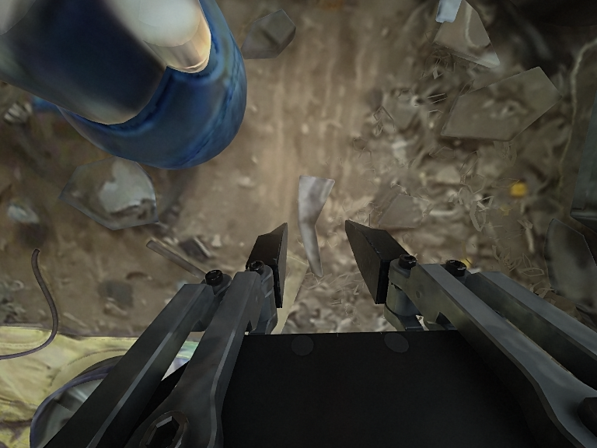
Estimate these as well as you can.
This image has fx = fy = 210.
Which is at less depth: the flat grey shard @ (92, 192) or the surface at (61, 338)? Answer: flat grey shard @ (92, 192)
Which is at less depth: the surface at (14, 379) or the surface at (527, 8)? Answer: surface at (527, 8)
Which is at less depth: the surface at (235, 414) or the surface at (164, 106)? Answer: surface at (235, 414)
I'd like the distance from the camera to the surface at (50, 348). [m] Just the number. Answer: 0.184
